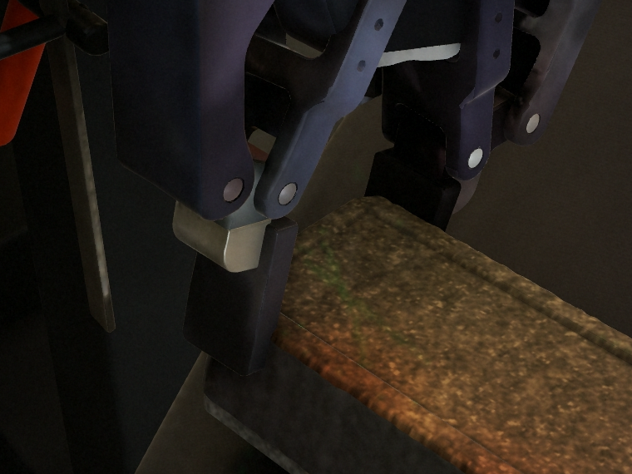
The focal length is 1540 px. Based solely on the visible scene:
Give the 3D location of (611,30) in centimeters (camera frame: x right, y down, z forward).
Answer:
(9.5, -6.6, 49.2)

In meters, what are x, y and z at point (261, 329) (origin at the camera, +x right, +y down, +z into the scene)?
(-0.012, 0.020, 0.327)

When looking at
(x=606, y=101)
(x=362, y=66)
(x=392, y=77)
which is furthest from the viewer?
(x=606, y=101)

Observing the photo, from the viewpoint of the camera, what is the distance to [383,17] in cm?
30.4

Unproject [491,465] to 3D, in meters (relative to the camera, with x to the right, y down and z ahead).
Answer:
(0.034, 0.044, 0.299)

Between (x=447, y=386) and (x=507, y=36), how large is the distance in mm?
78

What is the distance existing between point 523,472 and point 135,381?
2.095 feet

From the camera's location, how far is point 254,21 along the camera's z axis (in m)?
0.28

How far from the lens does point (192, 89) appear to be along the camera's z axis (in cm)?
27.7

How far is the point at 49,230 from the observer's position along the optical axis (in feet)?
2.87

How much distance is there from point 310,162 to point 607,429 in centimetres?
8.0

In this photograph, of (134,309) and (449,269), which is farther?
(134,309)

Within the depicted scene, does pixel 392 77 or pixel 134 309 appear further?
pixel 134 309

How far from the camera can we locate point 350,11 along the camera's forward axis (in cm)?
29.9

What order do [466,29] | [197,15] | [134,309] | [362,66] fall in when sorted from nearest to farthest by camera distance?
[197,15], [362,66], [466,29], [134,309]

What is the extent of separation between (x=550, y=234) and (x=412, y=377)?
11.9 cm

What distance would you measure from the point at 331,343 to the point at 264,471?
50mm

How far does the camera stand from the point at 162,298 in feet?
2.88

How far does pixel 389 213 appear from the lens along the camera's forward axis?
0.36 meters

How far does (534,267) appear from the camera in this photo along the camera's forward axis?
0.42 m

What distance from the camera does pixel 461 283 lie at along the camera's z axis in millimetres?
343

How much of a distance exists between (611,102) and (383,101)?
5.05 inches
